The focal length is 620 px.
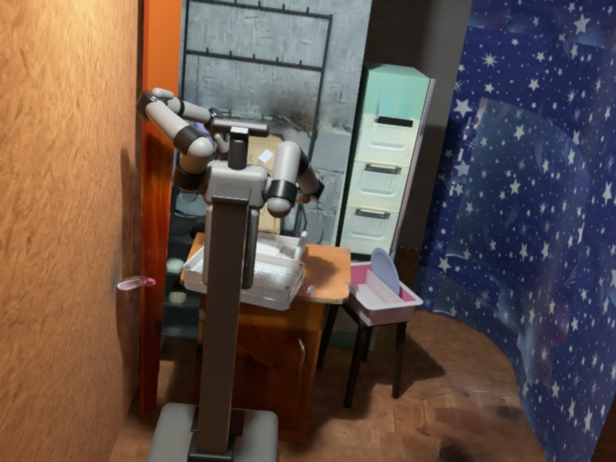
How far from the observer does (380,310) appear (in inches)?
108.96

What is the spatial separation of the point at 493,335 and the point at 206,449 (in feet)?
6.841

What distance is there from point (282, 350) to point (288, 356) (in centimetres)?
3.5

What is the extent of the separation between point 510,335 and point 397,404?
0.878 meters

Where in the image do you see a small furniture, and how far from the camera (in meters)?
(363, 338), 2.847 meters

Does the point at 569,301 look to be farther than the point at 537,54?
No

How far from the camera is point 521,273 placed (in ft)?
11.164

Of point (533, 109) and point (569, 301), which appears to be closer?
point (569, 301)

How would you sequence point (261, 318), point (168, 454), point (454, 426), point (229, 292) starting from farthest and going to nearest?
point (454, 426)
point (261, 318)
point (168, 454)
point (229, 292)

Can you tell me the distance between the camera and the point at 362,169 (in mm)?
3054

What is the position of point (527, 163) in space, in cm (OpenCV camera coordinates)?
(117.9, -36.4, 334.8)

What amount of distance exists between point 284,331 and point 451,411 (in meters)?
1.071

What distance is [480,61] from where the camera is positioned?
3.360 metres

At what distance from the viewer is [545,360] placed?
2890 millimetres

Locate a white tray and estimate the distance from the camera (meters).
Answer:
(279, 263), 2.477 meters

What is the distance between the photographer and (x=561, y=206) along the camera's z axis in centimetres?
304.7

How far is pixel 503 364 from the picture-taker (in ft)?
11.411

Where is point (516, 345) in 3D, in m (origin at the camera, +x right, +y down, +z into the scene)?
(1.140, 0.624, 3.400)

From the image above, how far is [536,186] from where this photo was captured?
329.4 cm
